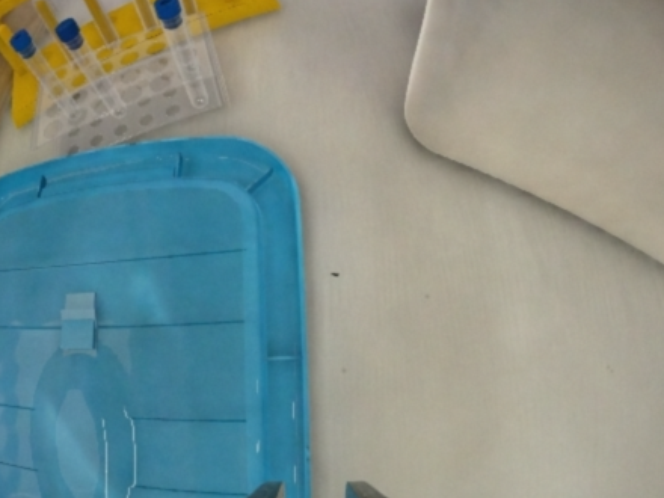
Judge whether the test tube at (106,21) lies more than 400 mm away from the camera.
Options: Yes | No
No
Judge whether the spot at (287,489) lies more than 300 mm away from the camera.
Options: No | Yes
No
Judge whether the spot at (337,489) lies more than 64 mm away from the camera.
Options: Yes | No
Yes
